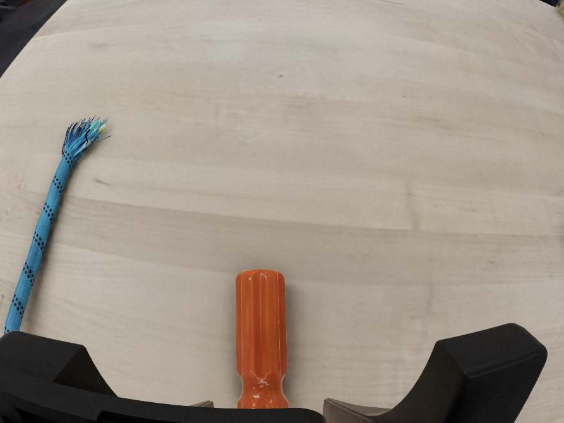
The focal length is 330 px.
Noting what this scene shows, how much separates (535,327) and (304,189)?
0.222m

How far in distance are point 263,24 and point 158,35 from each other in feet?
0.420

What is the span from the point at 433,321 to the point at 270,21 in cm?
35.7

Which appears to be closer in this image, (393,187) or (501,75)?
(393,187)

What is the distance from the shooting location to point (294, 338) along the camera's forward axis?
0.658ft

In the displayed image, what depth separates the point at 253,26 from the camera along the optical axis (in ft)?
1.123

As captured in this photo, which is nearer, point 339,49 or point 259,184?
point 259,184

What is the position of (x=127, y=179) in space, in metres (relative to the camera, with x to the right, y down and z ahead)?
(-0.126, -0.024, 0.248)

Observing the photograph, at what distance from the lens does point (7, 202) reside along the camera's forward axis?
233 mm

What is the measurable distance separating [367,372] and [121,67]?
1.213ft

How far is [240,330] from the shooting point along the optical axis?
0.179 metres

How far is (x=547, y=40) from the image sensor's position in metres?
0.391

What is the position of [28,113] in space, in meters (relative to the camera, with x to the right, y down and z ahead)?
(-0.286, -0.104, 0.282)

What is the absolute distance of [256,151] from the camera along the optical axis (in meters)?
0.262

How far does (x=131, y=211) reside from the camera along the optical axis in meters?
0.235

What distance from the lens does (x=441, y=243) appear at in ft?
0.755

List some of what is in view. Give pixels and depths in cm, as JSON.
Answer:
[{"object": "orange screwdriver", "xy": [260, 296], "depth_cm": 18.0}, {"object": "blue rope", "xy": [81, 137], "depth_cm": 25.0}]

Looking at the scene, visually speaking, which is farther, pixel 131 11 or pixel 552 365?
pixel 131 11
